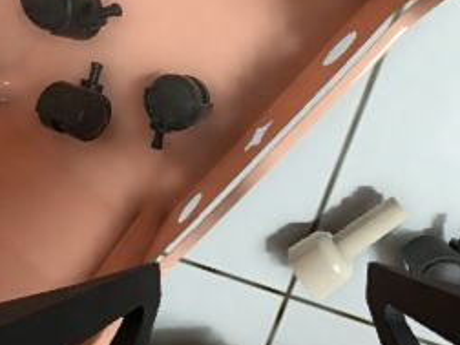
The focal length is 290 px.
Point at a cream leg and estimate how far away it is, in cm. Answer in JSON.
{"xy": [313, 269], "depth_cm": 19.5}
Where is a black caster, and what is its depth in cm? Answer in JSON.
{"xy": [66, 97], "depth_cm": 18.8}
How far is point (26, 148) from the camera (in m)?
0.213
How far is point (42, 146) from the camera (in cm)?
22.3
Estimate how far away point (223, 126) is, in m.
0.216
